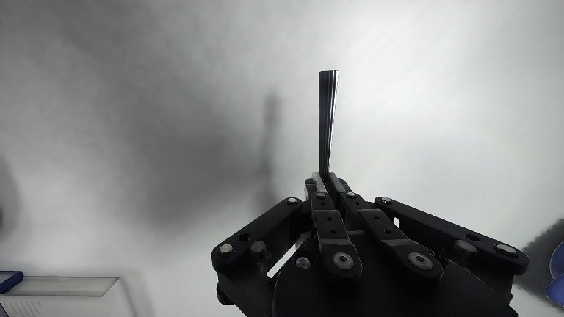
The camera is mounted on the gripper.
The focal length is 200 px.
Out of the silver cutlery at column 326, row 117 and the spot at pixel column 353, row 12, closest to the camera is the silver cutlery at column 326, row 117.
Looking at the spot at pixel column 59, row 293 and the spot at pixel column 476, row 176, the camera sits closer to the spot at pixel column 476, row 176.
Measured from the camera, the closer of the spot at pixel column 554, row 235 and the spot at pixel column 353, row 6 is the spot at pixel column 353, row 6.
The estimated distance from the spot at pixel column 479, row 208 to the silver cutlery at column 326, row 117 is 28.2 centimetres.
